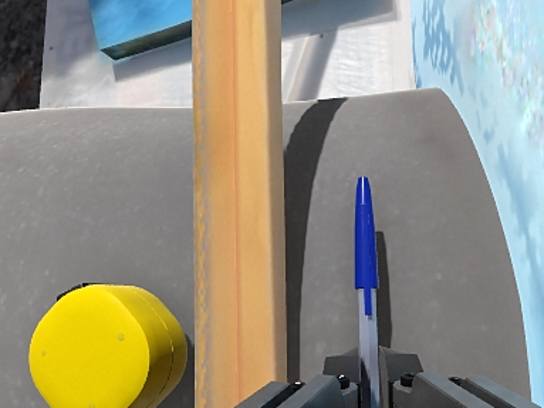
In this image, the depth of the yellow tape measure near (135, 356) is roughly 240 mm.
In this image, the depth of the pen near (370, 378) is roughly 212 mm.
In this image, the depth of point (321, 277) is roughly 261 mm.
In this image, the depth of point (475, 358) is roughly 224 mm.
In this image, the depth of point (66, 46) is roughly 828 mm.
In this image, the depth of point (435, 233) is roughly 248 mm.
Out of point (51, 387) and point (186, 167), closest to the camera is point (51, 387).
